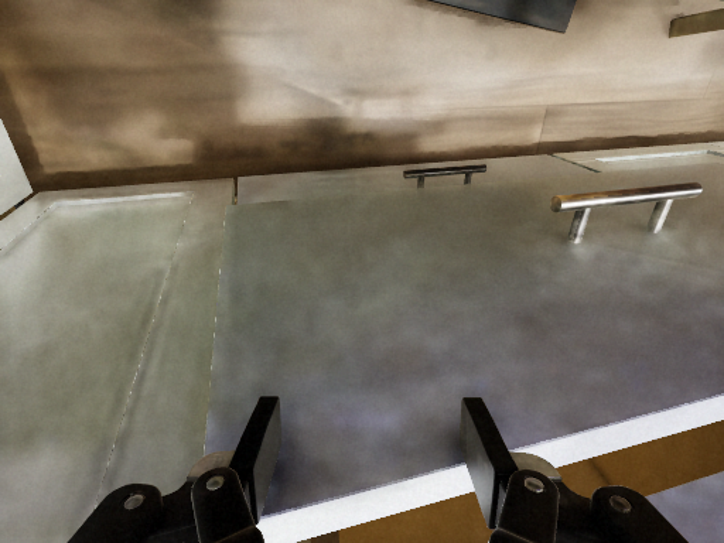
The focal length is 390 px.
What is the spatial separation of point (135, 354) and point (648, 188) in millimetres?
403

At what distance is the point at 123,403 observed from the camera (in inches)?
9.88

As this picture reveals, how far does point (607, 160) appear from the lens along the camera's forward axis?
764mm

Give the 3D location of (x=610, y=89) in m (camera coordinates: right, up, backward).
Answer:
(0.569, 0.416, -0.890)

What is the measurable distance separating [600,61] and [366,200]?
803mm

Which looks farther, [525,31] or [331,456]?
[525,31]

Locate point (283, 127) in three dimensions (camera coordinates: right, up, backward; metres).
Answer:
(-0.151, 0.276, -0.747)

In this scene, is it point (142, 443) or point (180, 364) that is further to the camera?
point (180, 364)

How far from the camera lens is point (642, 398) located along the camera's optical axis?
0.547 feet

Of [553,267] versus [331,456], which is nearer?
[331,456]

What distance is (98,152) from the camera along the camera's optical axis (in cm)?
68.7

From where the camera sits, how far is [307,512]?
0.128 metres

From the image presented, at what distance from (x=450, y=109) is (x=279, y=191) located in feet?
1.454

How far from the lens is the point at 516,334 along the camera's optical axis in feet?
0.666

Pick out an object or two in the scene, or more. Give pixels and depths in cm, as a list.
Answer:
- brownish slab (699, 23): 79.5 cm

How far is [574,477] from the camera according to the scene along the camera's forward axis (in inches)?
26.96

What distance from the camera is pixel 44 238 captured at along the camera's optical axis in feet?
1.517

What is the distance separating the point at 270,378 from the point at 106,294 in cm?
26.9
